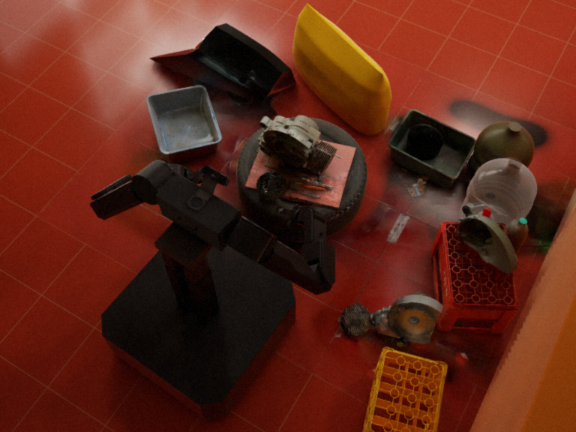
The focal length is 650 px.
What's the z-distance of the yellow plastic crate near [400, 358] from the camera?
[a] 2.5 m [b] 1.2 m [c] 5.2 m
=> a
How far into the scene is the curved metal shell near [493, 247], counting from the camera?
[a] 1.4 m [b] 2.6 m
=> b
If I'm looking through this camera, how far away is the yellow sack near [358, 91]?
[a] 11.9 m [b] 3.2 m [c] 23.1 m [d] 6.1 m
=> b
From this vantage point, how far off is the dark green bin near [454, 163]?
[a] 0.4 m [b] 0.8 m [c] 1.6 m [d] 3.3 m
=> d
Which one is farther, camera-wise: the grey tray near [195, 122] or the red plastic crate near [497, 307]?
[a] the grey tray [b] the red plastic crate
=> a
